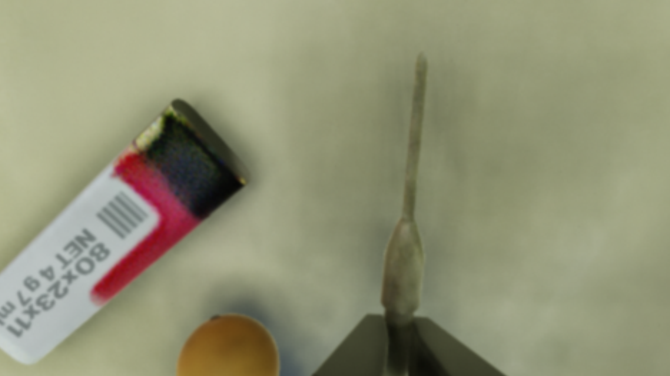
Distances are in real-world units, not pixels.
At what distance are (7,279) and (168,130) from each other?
0.056 metres

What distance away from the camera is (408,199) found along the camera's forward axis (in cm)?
8.8

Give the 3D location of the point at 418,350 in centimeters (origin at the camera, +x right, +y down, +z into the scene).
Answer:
(1.6, 3.1, 8.8)

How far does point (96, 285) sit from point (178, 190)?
32 millimetres

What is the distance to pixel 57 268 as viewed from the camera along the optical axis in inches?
4.24

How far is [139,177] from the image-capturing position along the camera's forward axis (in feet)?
0.323

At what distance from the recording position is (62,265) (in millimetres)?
107

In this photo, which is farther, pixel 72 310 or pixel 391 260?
pixel 72 310

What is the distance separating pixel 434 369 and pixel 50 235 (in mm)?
88

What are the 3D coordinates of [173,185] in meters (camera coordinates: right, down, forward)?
(-0.035, -0.001, 0.099)

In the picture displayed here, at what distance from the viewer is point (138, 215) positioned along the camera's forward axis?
0.102 meters

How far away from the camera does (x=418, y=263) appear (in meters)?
0.090

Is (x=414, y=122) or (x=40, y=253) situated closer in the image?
(x=414, y=122)

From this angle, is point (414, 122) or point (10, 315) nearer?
point (414, 122)

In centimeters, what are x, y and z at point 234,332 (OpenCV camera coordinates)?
(-2.3, 3.3, 10.5)

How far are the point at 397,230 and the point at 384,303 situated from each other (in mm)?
16

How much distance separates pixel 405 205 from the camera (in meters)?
0.088

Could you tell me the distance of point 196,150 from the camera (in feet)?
0.314

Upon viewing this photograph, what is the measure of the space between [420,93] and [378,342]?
0.046m

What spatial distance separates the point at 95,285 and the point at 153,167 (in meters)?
0.034

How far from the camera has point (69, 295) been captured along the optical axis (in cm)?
11.0
